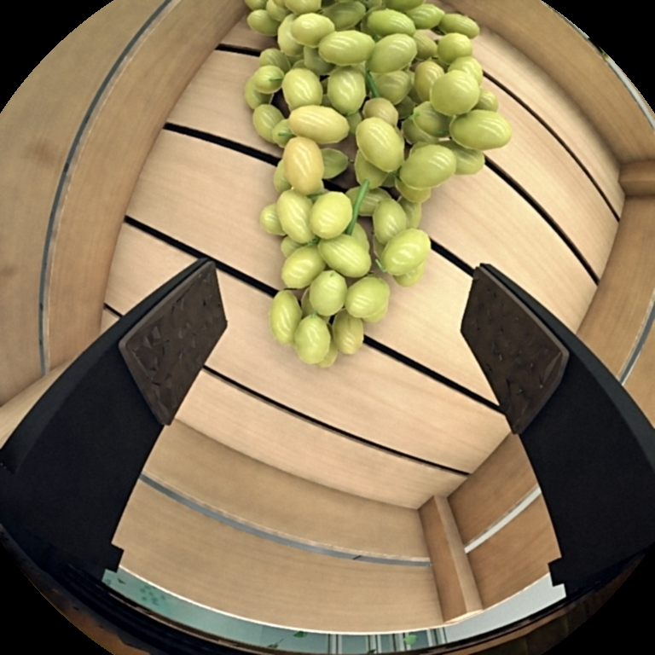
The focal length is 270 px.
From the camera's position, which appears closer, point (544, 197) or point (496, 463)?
point (544, 197)

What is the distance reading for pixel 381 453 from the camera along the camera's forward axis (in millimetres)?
201

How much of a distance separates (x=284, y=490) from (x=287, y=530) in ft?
0.122

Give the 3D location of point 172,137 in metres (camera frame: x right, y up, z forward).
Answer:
(-0.105, 0.129, 0.130)

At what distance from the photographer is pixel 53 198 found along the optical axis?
0.076m

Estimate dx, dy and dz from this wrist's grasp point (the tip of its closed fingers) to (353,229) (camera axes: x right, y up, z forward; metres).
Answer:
(0.008, 0.040, 0.049)

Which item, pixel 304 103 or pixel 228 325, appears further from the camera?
pixel 228 325

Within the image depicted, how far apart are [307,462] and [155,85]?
0.298 m

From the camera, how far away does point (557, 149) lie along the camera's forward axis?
0.122 m

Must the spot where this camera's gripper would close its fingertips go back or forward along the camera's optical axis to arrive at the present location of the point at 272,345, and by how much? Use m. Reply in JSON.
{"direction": "forward", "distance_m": 0.091}

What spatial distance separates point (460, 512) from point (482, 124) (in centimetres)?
29.0

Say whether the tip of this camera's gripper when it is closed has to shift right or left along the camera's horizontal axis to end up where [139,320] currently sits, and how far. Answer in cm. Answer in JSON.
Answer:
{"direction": "left", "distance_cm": 4.5}

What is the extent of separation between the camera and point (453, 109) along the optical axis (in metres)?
0.068

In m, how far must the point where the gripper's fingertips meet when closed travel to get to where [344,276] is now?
0.080

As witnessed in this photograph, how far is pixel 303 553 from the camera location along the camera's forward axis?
0.141 meters

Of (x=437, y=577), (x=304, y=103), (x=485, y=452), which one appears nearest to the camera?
(x=304, y=103)

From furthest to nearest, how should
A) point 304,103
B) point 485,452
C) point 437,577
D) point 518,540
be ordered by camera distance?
point 485,452 → point 437,577 → point 518,540 → point 304,103

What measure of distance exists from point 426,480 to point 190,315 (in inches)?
9.61

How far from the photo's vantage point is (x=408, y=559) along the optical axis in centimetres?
16.8

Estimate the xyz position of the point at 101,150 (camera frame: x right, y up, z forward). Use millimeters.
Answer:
(-130, 101, 91)

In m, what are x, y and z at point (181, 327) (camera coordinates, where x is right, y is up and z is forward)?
(-0.036, 0.000, 0.060)

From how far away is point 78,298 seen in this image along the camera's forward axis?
133mm

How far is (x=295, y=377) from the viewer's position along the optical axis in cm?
18.0

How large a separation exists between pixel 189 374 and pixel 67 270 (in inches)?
5.77

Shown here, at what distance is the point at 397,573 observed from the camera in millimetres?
147

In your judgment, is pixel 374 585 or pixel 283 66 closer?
pixel 283 66

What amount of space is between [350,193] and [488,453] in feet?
0.808
